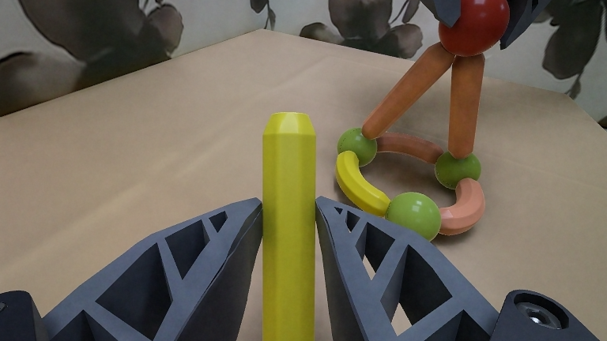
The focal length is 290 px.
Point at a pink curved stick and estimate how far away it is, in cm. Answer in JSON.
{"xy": [473, 202], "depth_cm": 19.8}
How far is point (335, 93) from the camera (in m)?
0.385
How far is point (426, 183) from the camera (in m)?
0.249
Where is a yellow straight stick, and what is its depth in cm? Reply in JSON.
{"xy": [285, 299], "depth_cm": 8.9}
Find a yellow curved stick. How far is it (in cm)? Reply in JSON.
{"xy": [361, 194], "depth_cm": 19.3}
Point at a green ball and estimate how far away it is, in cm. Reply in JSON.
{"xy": [367, 154], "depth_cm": 23.4}
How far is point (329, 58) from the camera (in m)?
0.509
